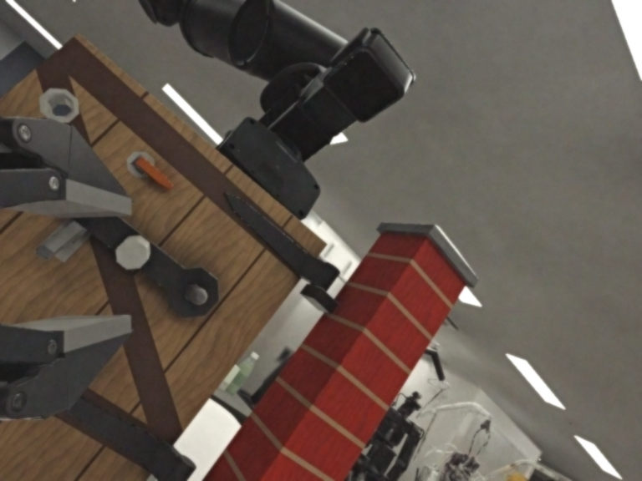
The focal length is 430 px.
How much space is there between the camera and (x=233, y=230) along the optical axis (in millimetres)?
241

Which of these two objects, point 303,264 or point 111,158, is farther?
point 303,264

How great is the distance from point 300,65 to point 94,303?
278mm

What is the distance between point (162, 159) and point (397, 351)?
0.158 metres

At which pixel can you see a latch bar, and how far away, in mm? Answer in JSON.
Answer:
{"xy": [157, 263], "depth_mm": 217}

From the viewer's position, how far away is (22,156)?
0.116 meters

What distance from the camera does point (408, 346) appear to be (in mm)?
227

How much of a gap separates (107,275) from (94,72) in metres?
0.101

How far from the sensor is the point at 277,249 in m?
0.250

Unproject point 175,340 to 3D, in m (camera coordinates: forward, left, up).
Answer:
(0.228, 0.077, -0.053)

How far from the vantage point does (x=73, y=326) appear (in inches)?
4.98

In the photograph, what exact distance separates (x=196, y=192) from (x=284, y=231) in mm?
55

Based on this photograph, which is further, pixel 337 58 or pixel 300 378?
pixel 337 58

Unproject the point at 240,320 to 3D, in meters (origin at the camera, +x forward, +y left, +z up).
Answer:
(0.243, 0.045, -0.045)

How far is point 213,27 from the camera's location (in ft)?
1.590

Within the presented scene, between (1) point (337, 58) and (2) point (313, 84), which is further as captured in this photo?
(2) point (313, 84)

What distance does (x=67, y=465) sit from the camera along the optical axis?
207 mm

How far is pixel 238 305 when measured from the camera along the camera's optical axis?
0.242 metres
